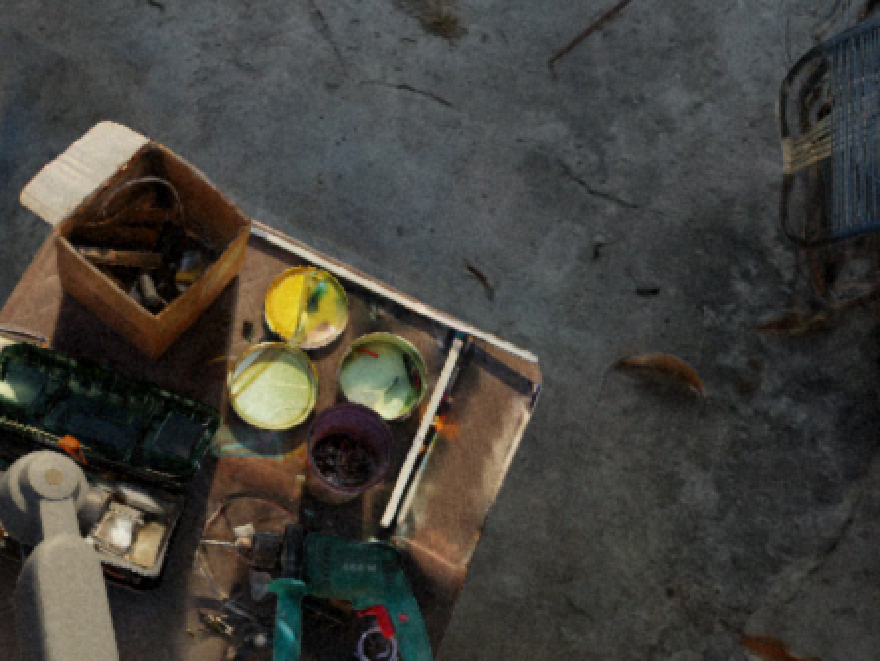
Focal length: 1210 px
Q: Any idea how wide the yellow round lid at (297, 299) is?
A: About 0.4 feet.
Q: Teleop here, how wide is the pale yellow lid at (275, 402) so I can set the jaws?
A: About 0.4 feet.
Q: How wide is the open brown box at (194, 260)?
A: About 1.0 feet.
Q: If I'm looking through this camera, how far away is the shallow round tin at (352, 378)?
A: About 5.9 feet.
